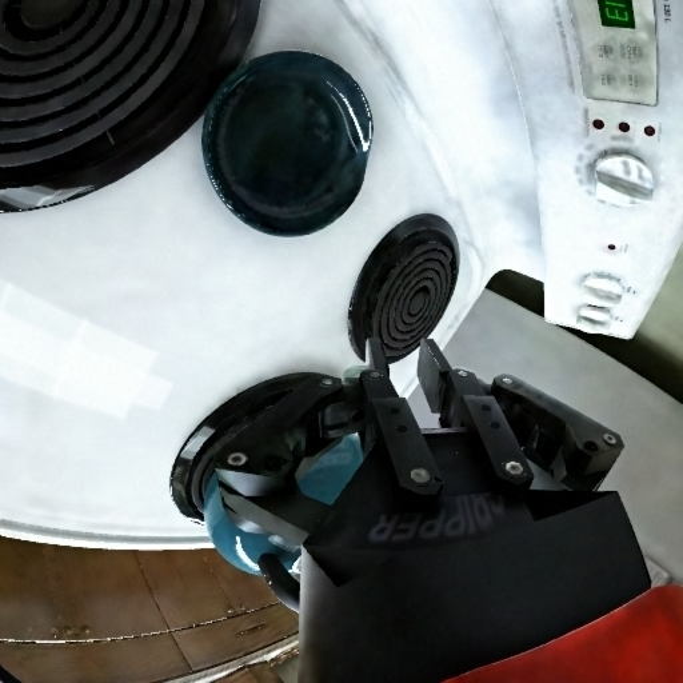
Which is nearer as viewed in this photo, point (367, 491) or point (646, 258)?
point (367, 491)

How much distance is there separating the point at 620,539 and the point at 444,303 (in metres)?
0.41

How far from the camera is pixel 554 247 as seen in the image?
0.28 metres

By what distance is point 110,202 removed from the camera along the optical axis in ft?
0.49

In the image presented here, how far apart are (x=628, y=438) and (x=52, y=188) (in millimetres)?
814

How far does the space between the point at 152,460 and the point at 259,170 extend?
25.6 cm

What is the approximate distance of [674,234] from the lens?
16.8 cm

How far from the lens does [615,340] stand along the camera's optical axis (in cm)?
60.7

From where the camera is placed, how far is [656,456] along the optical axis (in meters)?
0.40

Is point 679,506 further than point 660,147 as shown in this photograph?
Yes

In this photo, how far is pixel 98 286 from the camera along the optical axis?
0.549 ft

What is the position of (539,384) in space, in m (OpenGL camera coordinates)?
(0.397, -0.087, -0.588)

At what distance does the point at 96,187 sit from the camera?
0.450 feet

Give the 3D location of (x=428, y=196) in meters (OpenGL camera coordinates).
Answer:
(0.092, 0.152, -0.321)

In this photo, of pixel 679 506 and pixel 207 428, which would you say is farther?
pixel 679 506

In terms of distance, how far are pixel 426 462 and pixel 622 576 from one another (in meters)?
0.05

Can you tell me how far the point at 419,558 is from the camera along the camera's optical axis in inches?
1.69

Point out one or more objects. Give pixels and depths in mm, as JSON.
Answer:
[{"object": "stove knob", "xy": [623, 174], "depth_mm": 151}, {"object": "brown flat panel", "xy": [123, 599], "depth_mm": 869}, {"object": "brown rectangular panel", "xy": [272, 626], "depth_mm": 1244}, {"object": "brown flat panels", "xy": [187, 582], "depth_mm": 1197}, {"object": "dark spoon rest dish", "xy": [292, 158], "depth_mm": 205}]
